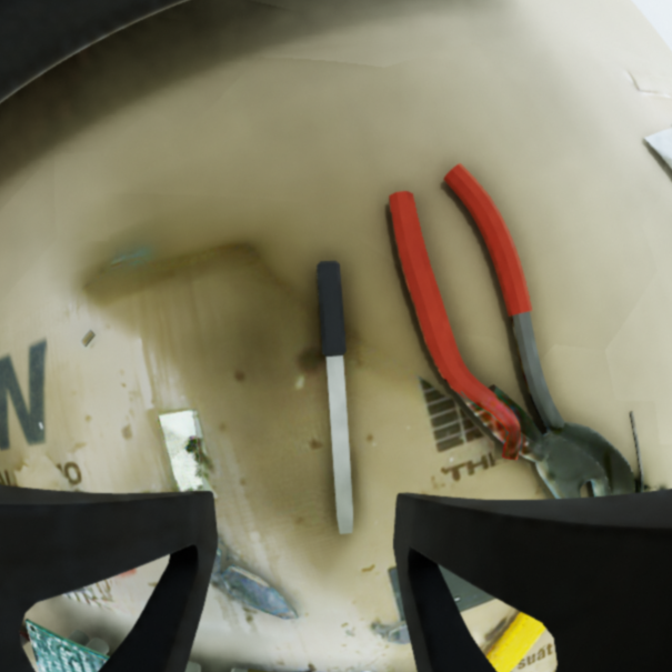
**Question:** Estimate how far the small whitish strip at 183,432 lies from the pliers at 565,448 in the physical scene.
(A) 10.3 inches
(B) 16.7 inches
(C) 6.4 inches
(D) 4.0 inches
**Answer:** C

**Question:** Estimate how far the spot at pixel 431,110 lies from the spot at pixel 270,10 in the physical scene.
(A) 2.4 inches
(B) 1.3 inches
(C) 4.5 inches
**Answer:** C

**Question:** Estimate how far the spot at pixel 482,94 lies from the spot at pixel 343,40 in the physical scene.
(A) 1.6 inches
(B) 3.2 inches
**Answer:** B

**Question:** Estimate how far the spot at pixel 269,194 lies from the spot at pixel 418,62 in the physical scene.
(A) 4.4 inches
(B) 11.3 inches
(C) 7.1 inches
(D) 18.0 inches
**Answer:** A

